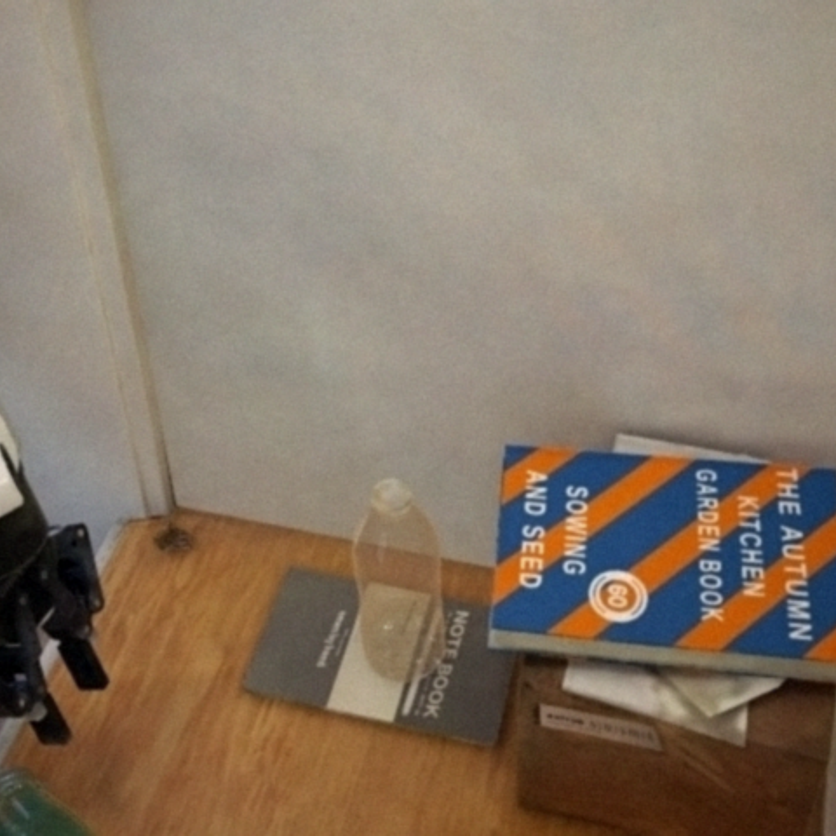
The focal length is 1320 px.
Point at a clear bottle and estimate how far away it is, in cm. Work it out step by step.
Pixel: (392, 605)
Endpoints: (359, 594), (440, 590)
Size in pixels = sqrt((440 - 359)^2 + (594 - 590)^2) = 81 px
Real size: about 6.2 cm
Depth = focal length * real size / size in pixels = 1320 * 6.2 / 81 = 101.0 cm
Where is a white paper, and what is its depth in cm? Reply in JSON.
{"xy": [624, 687], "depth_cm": 86.9}
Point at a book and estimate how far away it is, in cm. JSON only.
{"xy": [676, 561], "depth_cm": 87.9}
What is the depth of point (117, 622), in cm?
112.4
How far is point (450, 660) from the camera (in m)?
1.081
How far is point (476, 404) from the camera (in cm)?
102.1
